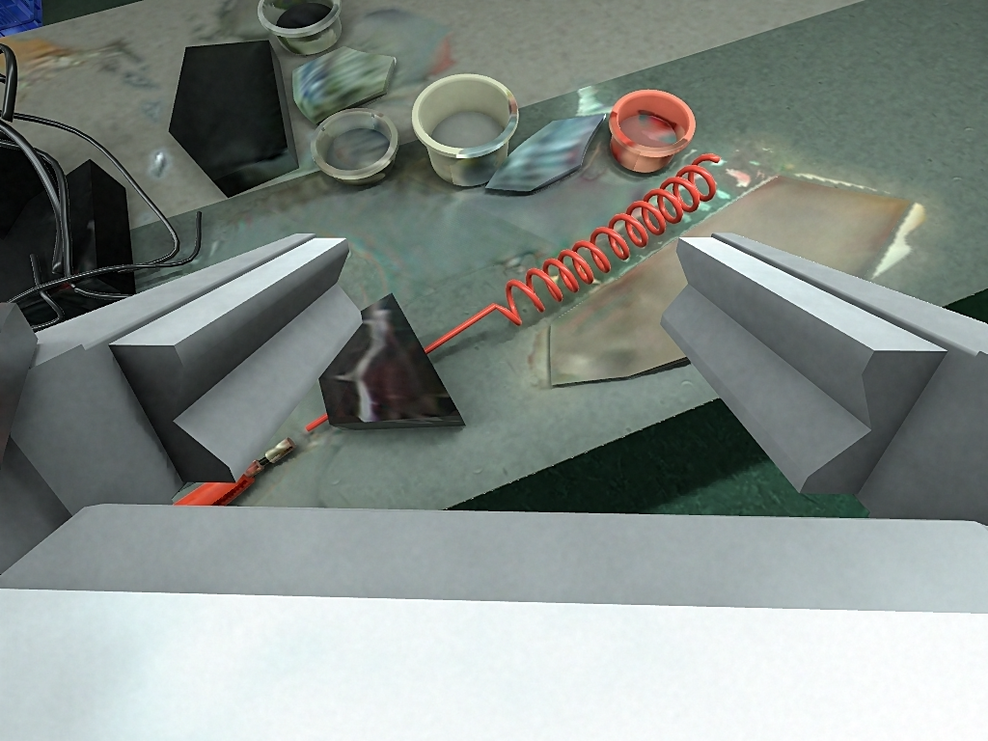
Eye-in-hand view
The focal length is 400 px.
Prompt: More than 30 centimetres wide: is that true of the grey-beige tub @ column 360, row 137?
Response: no

